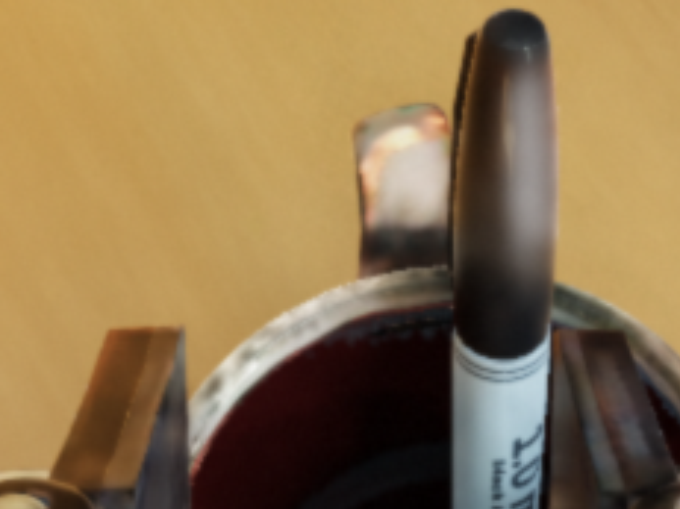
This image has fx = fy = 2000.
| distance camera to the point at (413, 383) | 28.4 cm. |
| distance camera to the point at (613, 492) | 15.4 cm. |
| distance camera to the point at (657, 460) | 16.0 cm. |
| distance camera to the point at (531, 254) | 23.0 cm. |
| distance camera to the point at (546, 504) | 30.7 cm. |
